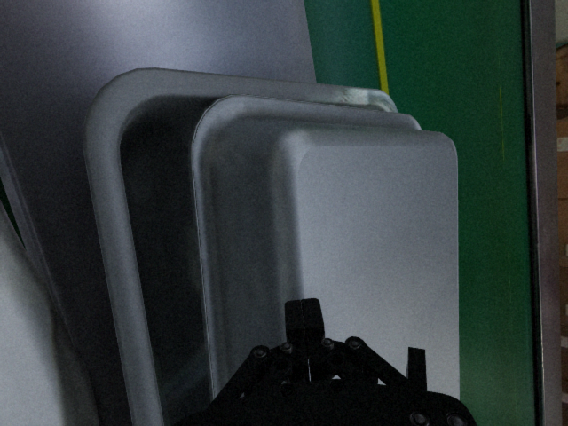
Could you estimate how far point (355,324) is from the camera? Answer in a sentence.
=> The camera's distance to point (355,324) comes out to 22.3cm.
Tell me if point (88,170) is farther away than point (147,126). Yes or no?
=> no
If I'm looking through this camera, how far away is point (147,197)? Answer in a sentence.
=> Point (147,197) lies at roughly 22.5cm from the camera.
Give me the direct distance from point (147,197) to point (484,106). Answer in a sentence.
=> The distance of point (147,197) from point (484,106) is about 69.9cm.
